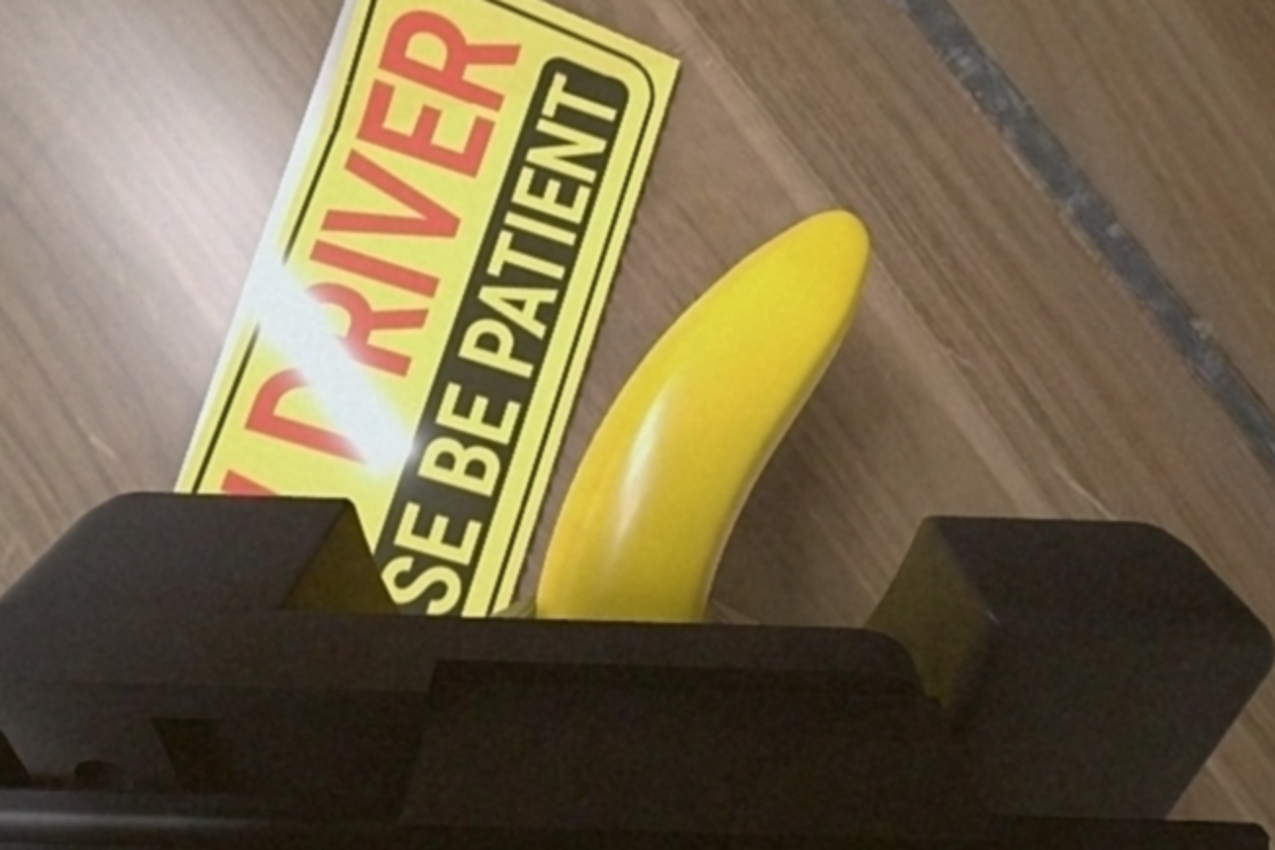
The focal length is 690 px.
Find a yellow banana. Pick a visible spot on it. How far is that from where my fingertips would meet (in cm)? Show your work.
Where the fingertips would meet: pixel (617, 615), depth ~ 15.7 cm
Yellow banana: pixel (662, 441), depth ~ 13.1 cm
Forward = object depth - fingertip depth = 13.1 - 15.7 = -2.6 cm
Right of the fingertips ~ 0.9 cm
Down from the fingertips ~ -4.3 cm
Straight-line distance = sqrt(forward**2 + right**2 + down**2) = sqrt((-2.6)**2 + 0.9**2 + (-4.3)**2) = 5.1 cm
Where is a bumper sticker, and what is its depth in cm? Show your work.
Location: (472, 208)
Opposite edges: (280, 233), (591, 344)
Size in the image = sqrt((591 - 280)**2 + (344 - 233)**2) = 330 px
Real size ~ 10.0 cm
Distance = focal length * real size / size in the image = 690 * 10.0 / 330 = 20.9 cm
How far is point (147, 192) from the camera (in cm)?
20.9
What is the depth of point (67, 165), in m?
0.21
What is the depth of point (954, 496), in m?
0.23
